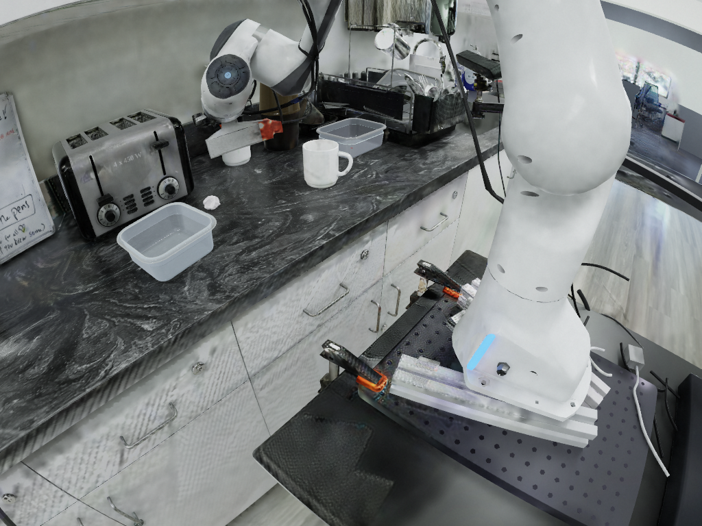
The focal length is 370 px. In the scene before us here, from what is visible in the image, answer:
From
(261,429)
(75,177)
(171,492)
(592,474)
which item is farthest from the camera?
(261,429)

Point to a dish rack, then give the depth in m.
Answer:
[388,104], 1.000 m

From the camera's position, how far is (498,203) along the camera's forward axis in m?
1.42

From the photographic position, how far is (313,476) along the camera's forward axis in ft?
1.36

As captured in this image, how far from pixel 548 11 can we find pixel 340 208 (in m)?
0.55

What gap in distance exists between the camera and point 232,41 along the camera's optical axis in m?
0.49

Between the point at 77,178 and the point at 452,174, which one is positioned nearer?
the point at 77,178

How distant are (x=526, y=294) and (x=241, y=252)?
448 millimetres

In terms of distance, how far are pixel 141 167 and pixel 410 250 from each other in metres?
0.67

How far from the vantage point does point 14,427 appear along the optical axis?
297mm

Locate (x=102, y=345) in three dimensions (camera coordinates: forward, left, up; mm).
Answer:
(425, 351, -117)

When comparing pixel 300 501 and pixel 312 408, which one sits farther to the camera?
pixel 312 408

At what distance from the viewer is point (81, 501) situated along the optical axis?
0.41 meters

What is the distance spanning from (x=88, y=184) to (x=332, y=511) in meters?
0.68

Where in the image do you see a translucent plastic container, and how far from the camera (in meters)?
(149, 245), 0.603 meters

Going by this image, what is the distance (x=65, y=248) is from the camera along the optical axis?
605 millimetres

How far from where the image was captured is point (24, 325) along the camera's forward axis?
43.3cm

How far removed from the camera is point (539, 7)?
0.703 ft

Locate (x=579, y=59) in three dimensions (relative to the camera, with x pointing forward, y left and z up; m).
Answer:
(0.200, -0.166, 0.147)
